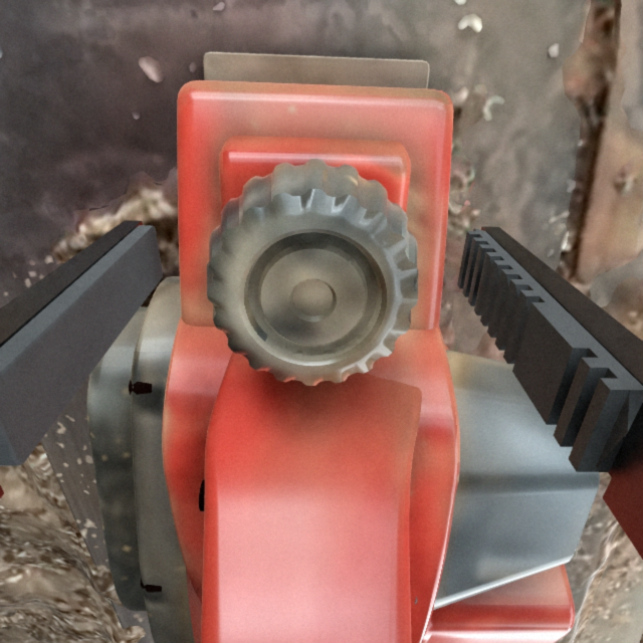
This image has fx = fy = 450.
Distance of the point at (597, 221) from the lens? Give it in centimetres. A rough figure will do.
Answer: Its depth is about 17 cm.
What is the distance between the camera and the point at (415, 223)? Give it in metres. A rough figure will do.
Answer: It's roughly 0.12 m from the lens.
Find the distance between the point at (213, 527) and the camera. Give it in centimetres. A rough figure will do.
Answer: 9 cm, roughly.
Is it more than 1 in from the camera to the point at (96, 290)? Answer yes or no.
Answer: yes
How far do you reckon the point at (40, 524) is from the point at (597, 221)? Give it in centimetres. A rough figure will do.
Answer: That's roughly 31 cm.
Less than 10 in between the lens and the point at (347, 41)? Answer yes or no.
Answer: yes
